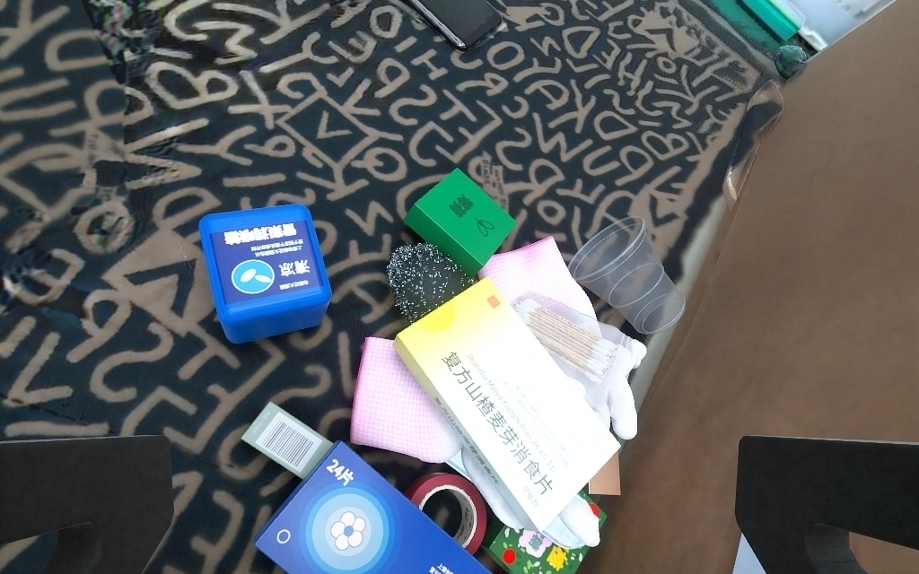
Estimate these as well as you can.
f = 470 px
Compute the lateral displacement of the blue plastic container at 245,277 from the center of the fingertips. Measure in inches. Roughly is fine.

4 to the left

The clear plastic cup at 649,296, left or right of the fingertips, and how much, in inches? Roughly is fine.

5 to the right

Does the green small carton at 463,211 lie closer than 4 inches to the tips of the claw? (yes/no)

No.

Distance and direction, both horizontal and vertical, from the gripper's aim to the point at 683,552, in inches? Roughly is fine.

4 to the right / 5 down

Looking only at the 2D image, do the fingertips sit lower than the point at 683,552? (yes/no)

No.

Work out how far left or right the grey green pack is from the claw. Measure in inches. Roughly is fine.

3 to the left

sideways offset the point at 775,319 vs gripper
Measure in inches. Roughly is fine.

8 to the right

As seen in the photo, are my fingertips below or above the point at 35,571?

Above.

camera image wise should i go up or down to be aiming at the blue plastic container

up

